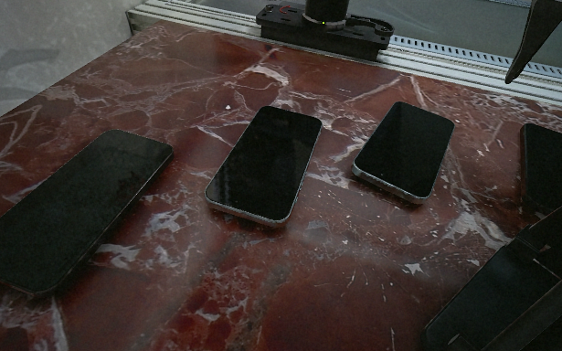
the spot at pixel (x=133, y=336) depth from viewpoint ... 17.4 cm
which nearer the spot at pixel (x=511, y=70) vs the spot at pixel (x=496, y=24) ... the spot at pixel (x=511, y=70)
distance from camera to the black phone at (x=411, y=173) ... 27.0 cm
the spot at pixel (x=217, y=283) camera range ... 20.0 cm
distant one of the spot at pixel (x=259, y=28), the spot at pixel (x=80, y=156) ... the spot at pixel (x=259, y=28)
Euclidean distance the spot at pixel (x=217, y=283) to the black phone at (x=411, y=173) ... 19.0 cm
